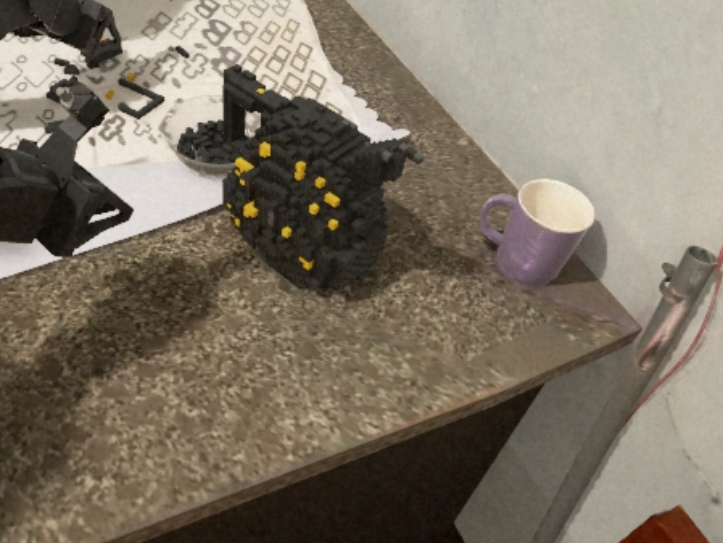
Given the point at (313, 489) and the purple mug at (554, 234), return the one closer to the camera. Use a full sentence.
Between the point at (313, 489) and the purple mug at (554, 234), the one more in the foreground is the purple mug at (554, 234).
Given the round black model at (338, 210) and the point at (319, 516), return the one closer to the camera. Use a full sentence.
Between the round black model at (338, 210) and the point at (319, 516), the one more in the foreground is the round black model at (338, 210).
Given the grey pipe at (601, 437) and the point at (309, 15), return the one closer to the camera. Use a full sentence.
Between the grey pipe at (601, 437) and the point at (309, 15), the one more in the foreground is the grey pipe at (601, 437).
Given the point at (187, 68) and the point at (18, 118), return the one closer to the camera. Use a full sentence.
Between the point at (187, 68) and the point at (18, 118), the one more in the foreground is the point at (18, 118).
